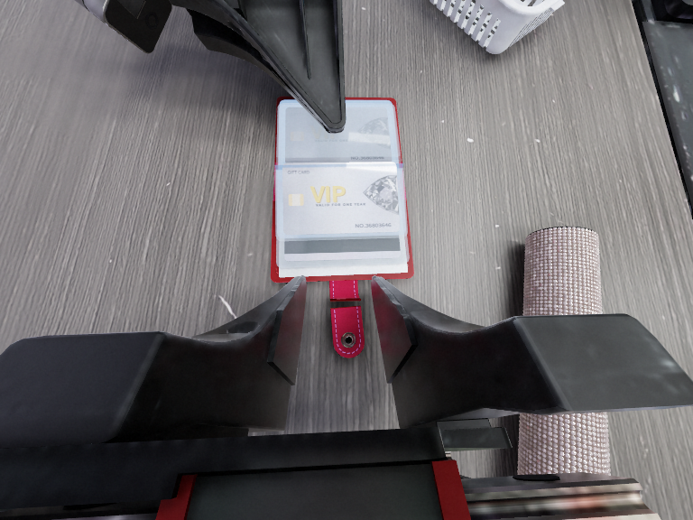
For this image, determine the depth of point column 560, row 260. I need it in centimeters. It's about 14.5 centimeters away.
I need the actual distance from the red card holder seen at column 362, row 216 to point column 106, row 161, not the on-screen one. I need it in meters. roughly 0.207 meters
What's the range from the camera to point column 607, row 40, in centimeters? About 23.6 centimeters from the camera.
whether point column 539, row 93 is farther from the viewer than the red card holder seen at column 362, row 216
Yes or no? yes
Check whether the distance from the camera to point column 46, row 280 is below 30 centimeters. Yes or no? yes
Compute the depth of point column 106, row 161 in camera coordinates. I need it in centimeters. It's 18.2 centimeters away.
